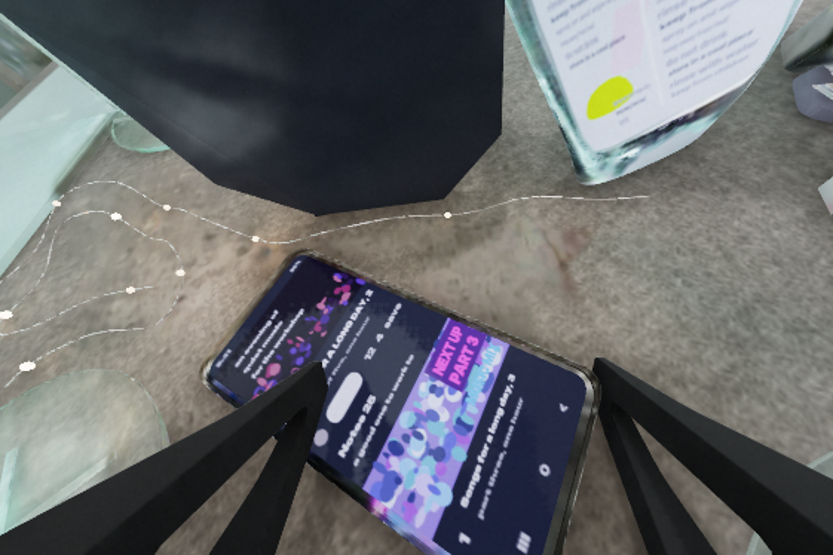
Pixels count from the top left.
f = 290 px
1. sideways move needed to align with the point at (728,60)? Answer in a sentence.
Measured sideways from the fingers, the position of the point at (728,60) is 110mm right.
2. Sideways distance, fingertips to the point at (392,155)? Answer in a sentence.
I need to move sideways to line up with the point at (392,155), and the move is 31mm left.
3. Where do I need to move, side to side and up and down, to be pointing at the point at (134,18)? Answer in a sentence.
To line the gripper up with the point at (134,18), it should move 95mm left and 112mm up.
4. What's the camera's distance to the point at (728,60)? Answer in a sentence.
The camera sees the point at (728,60) at a depth of 119mm.
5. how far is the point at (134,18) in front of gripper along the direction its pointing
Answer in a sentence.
Looking down the gripper's axis, the fingertips are behind the point at (134,18) by 28mm.
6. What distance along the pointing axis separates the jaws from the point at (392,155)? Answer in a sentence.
Measured along the approach axis, the fingertips are short of the point at (392,155) by 66mm.
